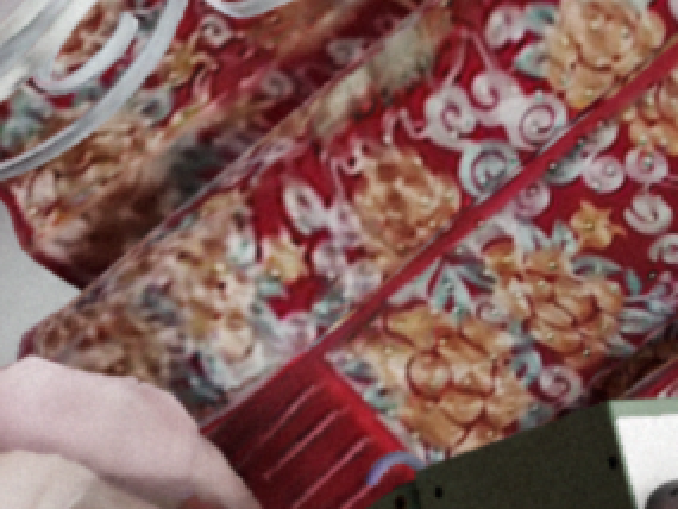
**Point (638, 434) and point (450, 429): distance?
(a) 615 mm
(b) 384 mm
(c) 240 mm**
b

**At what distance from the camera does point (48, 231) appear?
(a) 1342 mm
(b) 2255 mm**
a

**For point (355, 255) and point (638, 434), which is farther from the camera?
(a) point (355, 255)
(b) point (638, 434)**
a

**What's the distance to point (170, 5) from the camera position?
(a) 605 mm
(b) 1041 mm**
b

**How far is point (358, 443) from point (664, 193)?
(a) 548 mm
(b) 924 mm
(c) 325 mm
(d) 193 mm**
d

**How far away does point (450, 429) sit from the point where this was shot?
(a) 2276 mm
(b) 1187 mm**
b

